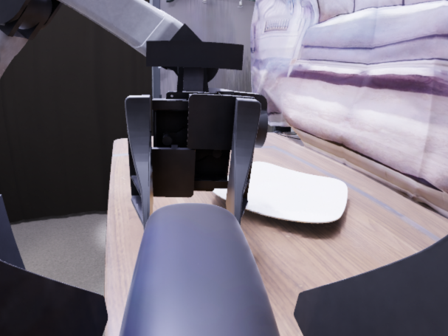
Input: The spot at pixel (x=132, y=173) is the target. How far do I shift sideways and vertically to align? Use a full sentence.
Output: For a straight-on approach to the spot at pixel (x=132, y=173), shift the end effector 56 mm to the left and 15 mm up.
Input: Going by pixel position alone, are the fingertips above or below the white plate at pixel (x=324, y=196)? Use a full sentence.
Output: In the frame, the fingertips are below the white plate at pixel (x=324, y=196).
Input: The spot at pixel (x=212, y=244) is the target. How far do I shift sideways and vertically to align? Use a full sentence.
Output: For a straight-on approach to the spot at pixel (x=212, y=244), shift the end effector 8 mm to the right and 1 mm up.
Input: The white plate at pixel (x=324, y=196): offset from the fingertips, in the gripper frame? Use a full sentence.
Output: Measured from the fingertips in the gripper's frame, the white plate at pixel (x=324, y=196) lies 229 mm to the right, 55 mm down and 320 mm forward.
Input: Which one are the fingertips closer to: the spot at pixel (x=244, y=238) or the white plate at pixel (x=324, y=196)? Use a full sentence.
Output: Of the white plate and the spot at pixel (x=244, y=238), the fingertips are closer to the spot at pixel (x=244, y=238).
